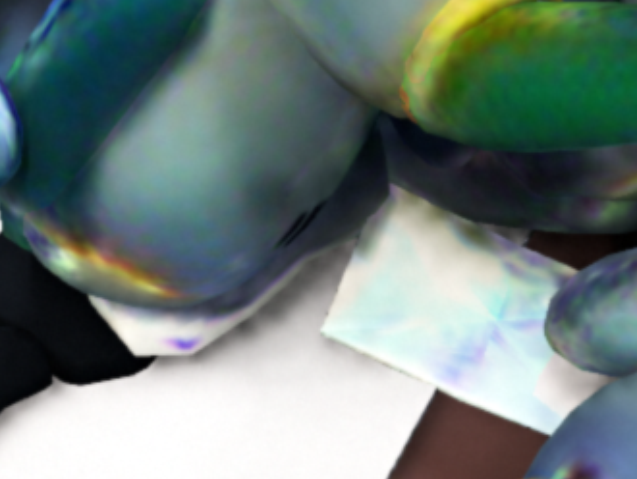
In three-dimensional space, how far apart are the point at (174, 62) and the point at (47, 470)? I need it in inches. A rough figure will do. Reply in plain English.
It comes to 4 inches.

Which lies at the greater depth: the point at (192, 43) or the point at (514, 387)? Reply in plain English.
The point at (514, 387) is deeper.

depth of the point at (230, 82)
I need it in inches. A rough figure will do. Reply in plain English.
Approximately 13 inches.

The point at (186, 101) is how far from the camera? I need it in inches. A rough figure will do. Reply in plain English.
Close to 13 inches.

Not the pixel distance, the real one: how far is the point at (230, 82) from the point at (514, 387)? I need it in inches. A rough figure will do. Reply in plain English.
Approximately 4 inches.

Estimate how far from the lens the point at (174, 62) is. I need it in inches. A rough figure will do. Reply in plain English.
The point at (174, 62) sits about 13 inches away.

